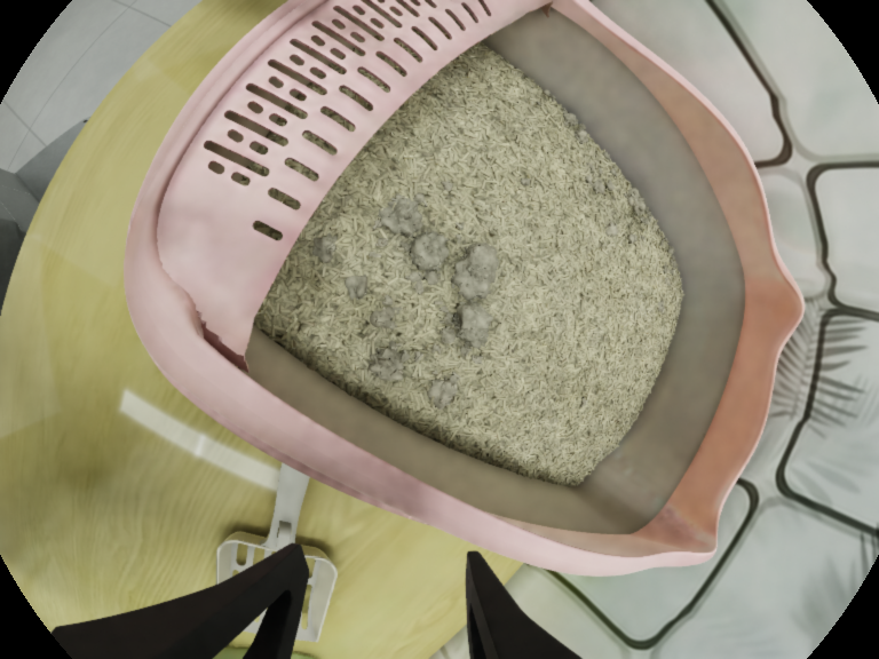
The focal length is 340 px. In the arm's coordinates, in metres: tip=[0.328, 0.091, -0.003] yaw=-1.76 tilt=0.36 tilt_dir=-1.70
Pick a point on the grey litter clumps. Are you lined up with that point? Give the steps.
Grey litter clumps: pixel (480, 275)
Going straight down, the gripper lands at: (359, 491)
Error right in the picture ≈ 0.091 m
Error up in the picture ≈ 0.084 m
Picture right, in the arm's axes = (cos(yaw), sin(yaw)) = (cos(-1.76), sin(-1.76)) = (-0.188, -0.982)
Picture up, in the arm's axes = (-sin(yaw), cos(yaw)) = (0.982, -0.188)
Move = error right × picture right + error up × picture up = 0.091 × (-0.188, -0.982) + 0.084 × (0.982, -0.188) = (0.065, -0.105) m
Goal = tip + move = (0.328, 0.091) + (0.065, -0.105) = (0.393, -0.014) m
Length of the move = √(0.065² + (-0.105)²) = 0.123 m
Lined up (within 0.02 m)? 0.123 ≥ 0.02, so no
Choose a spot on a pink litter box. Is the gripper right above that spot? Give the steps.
Pink litter box: pixel (618, 511)
Going straight down, the gripper lands at: (359, 491)
Error right in the picture ≈ 0.227 m
Error up in the picture ≈ -0.126 m
Picture right, in the arm's axes = (cos(yaw), sin(yaw)) = (cos(-1.76), sin(-1.76)) = (-0.188, -0.982)
Picture up, in the arm's axes = (-sin(yaw), cos(yaw)) = (0.982, -0.188)
Move = error right × picture right + error up × picture up = 0.227 × (-0.188, -0.982) + (-0.126) × (0.982, -0.188) = (-0.166, -0.199) m
Goal = tip + move = (0.328, 0.091) + (-0.166, -0.199) = (0.162, -0.108) m
Length of the move = √((-0.166)² + (-0.199)²) = 0.259 m
Lined up (within 0.02 m)? 0.259 ≥ 0.02, so no
